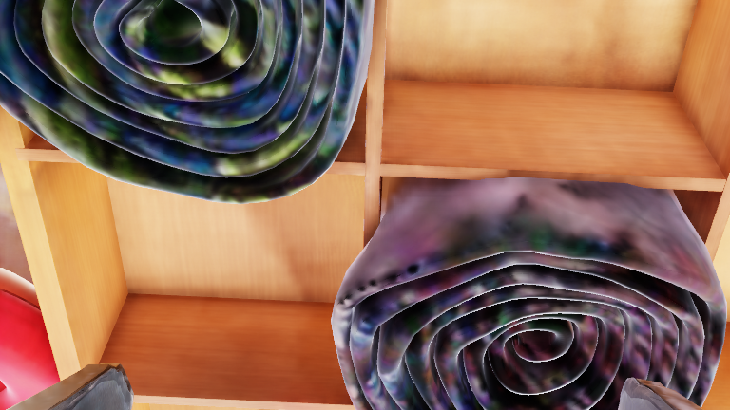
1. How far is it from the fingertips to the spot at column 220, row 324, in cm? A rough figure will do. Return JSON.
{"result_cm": 13}
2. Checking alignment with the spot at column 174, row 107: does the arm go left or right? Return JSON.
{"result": "left"}
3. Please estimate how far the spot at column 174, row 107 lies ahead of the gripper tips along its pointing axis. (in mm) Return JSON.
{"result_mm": 54}
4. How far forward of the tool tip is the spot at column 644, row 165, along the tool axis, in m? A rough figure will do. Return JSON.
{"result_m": 0.06}
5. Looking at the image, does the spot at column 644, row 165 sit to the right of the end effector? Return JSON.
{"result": true}
